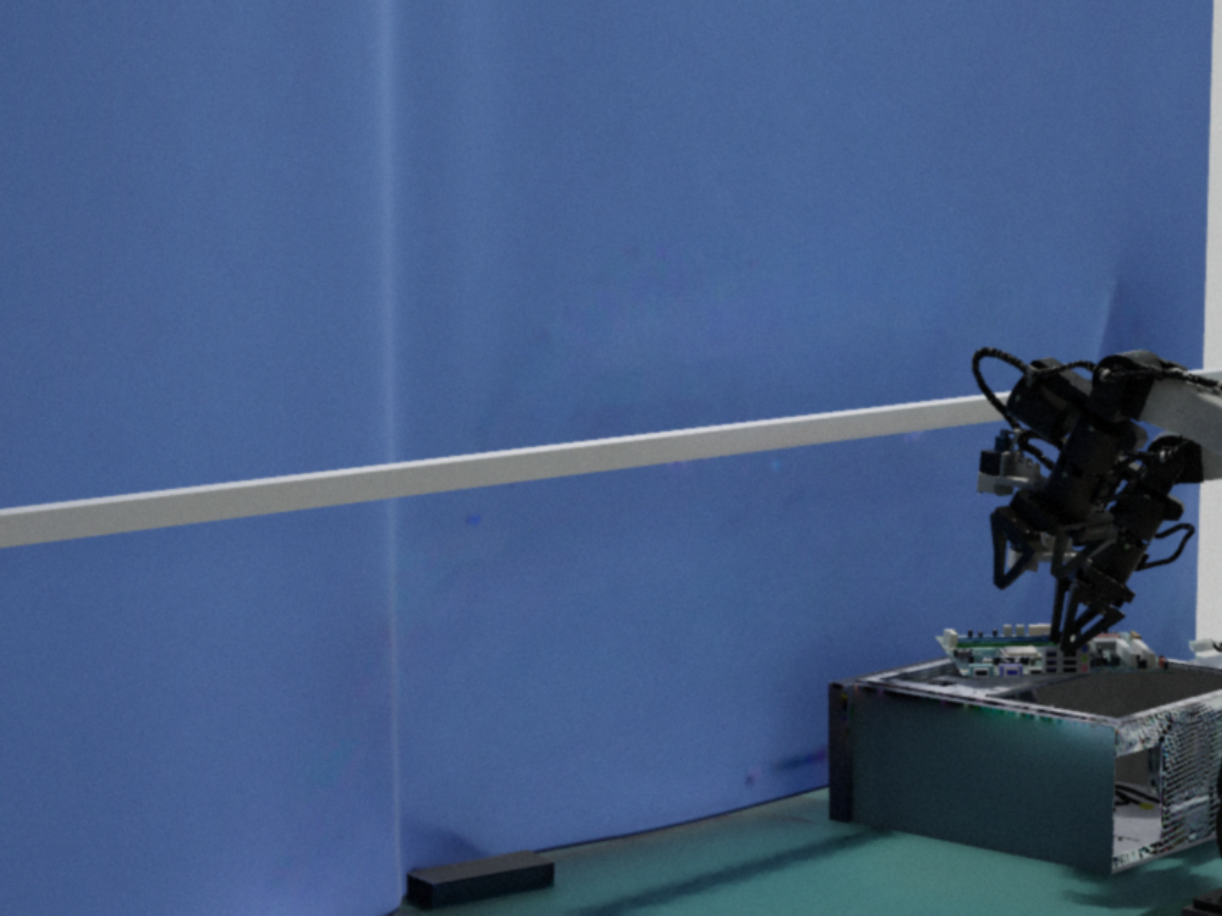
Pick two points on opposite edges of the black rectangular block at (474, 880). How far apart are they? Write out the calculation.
Physical size ≈ 15.8 cm
Edges: (407, 893), (553, 865)
Size in the image = √((553 - 407)² + (893 - 865)²) = 149 px
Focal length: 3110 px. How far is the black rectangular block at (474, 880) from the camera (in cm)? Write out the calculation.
Distance = focal length × physical size / size in the image = 3110 × 15.8 / 149 = 329.8 cm
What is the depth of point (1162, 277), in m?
4.205
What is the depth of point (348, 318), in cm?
303.6
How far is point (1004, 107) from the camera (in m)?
3.891
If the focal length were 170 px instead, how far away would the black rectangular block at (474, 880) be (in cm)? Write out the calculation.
Distance = focal length × physical size / size in the image = 170 × 15.8 / 149 = 18.0 cm
